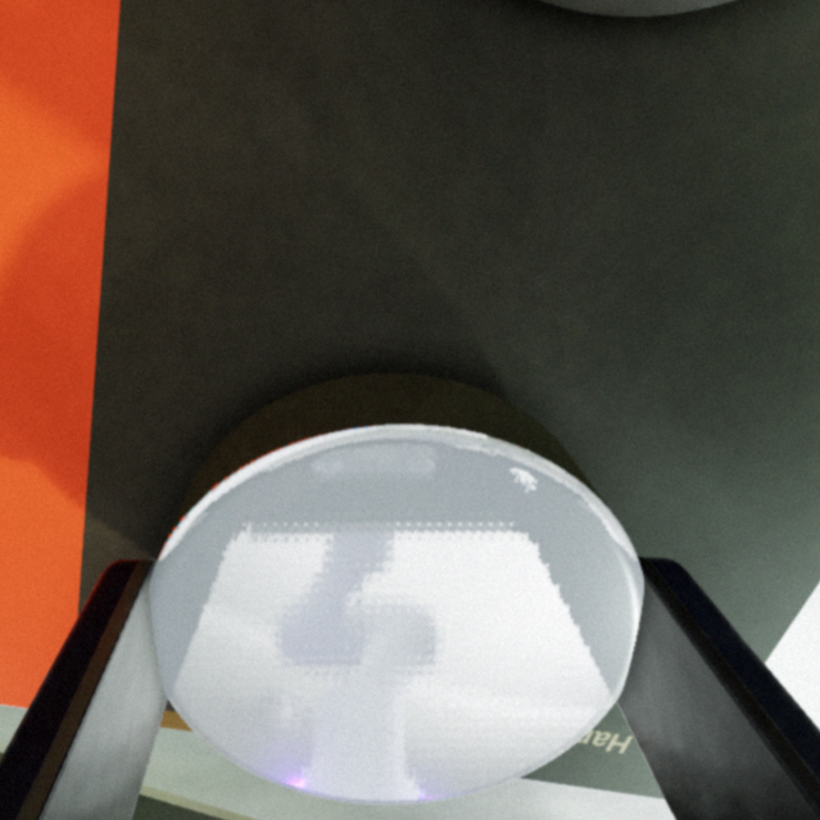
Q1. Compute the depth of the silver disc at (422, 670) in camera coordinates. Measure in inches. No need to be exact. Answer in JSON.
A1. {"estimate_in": 3}

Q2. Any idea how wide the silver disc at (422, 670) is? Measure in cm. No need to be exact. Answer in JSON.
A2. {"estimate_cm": 6}

